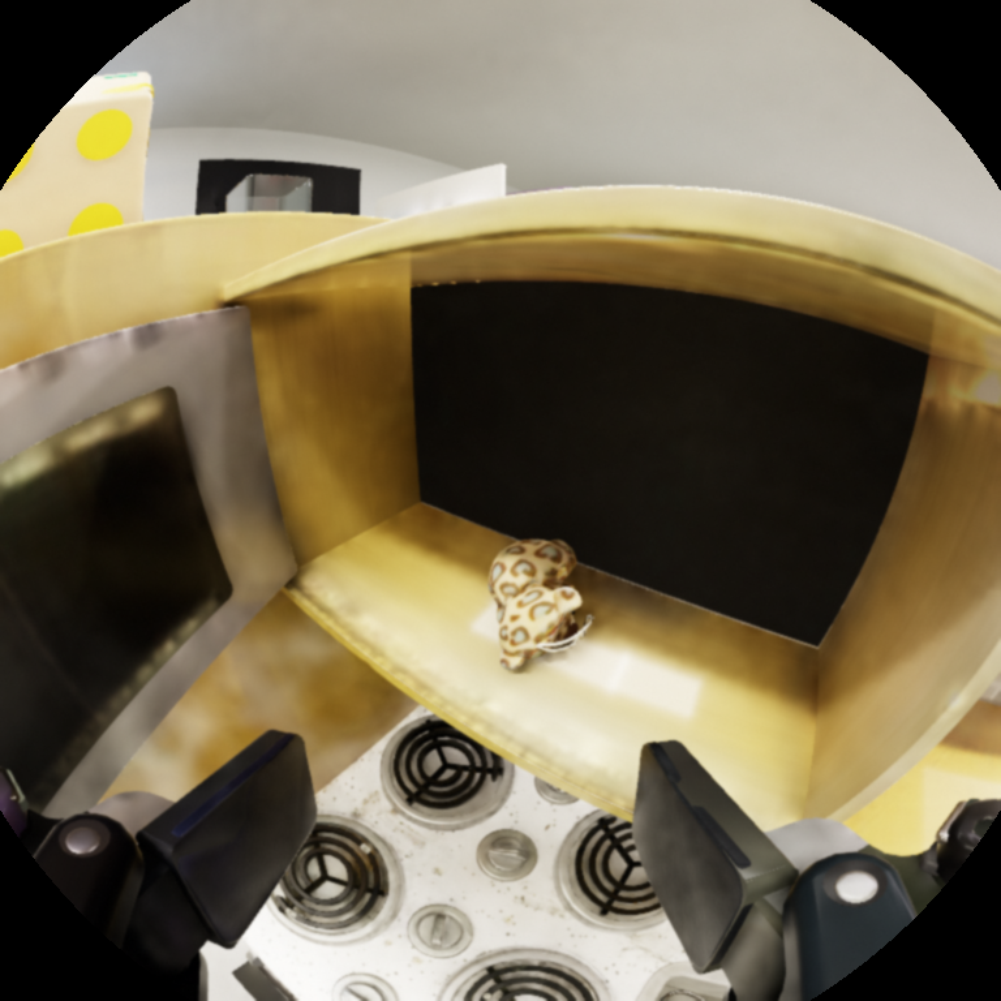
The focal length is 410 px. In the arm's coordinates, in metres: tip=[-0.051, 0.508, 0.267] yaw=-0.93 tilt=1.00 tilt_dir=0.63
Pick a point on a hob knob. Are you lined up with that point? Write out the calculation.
Hob knob: at (438, 933)
Where the gripper would land if it went straight down: (486, 910)
Gap right in the image ≈ -0.036 m
Gap up in the image ≈ -0.025 m
Image right, in the arm's axes = (cos(yaw), sin(yaw)) = (cos(-0.93), sin(-0.93)) = (0.598, -0.802)
Image up, in the arm's axes = (-sin(yaw), cos(yaw)) = (0.802, 0.598)
Move = gap right × image right + gap up × image up = -0.036 × (0.598, -0.802) + (-0.025) × (0.802, 0.598) = (-0.042, 0.014) m
New position = tip + move = (-0.051, 0.508) + (-0.042, 0.014) = (-0.093, 0.522) m
Length of the move = √((-0.042)² + 0.014²) = 0.044 m
Lined up (within 0.02 m)? 0.044 ≥ 0.02, so no
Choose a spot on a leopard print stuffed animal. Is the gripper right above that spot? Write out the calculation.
Leopard print stuffed animal: at (542, 609)
Where the gripper would land if it went straight down: (486, 910)
Gap right in the image ≈ 0.025 m
Gap up in the image ≈ 0.100 m
Image right, in the arm's axes = (cos(yaw), sin(yaw)) = (cos(-0.93), sin(-0.93)) = (0.598, -0.802)
Image up, in the arm's axes = (-sin(yaw), cos(yaw)) = (0.802, 0.598)
Move = gap right × image right + gap up × image up = 0.025 × (0.598, -0.802) + 0.100 × (0.802, 0.598) = (0.095, 0.040) m
New position = tip + move = (-0.051, 0.508) + (0.095, 0.040) = (0.044, 0.548) m
Length of the move = √(0.095² + 0.040²) = 0.103 m
Lined up (within 0.02 m)? 0.103 ≥ 0.02, so no
